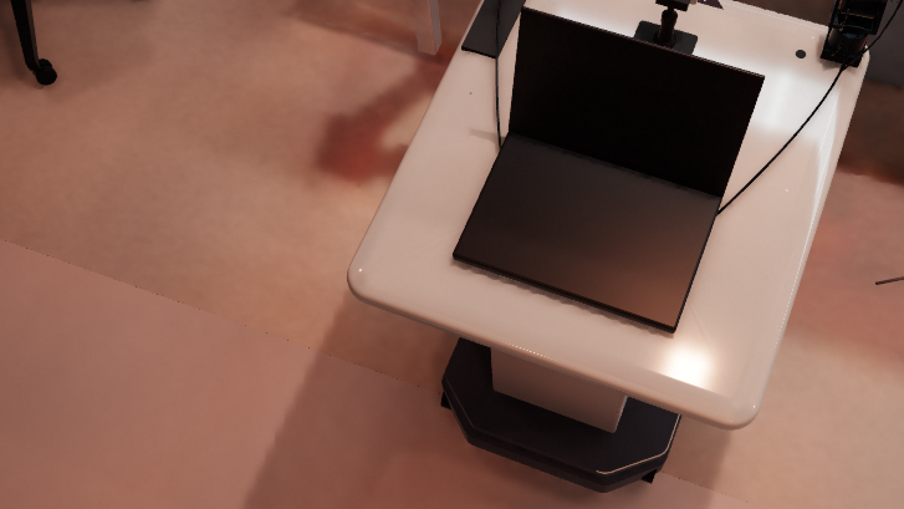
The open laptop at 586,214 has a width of 0.38 meters.
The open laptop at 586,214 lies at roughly 1.71 meters from the camera.
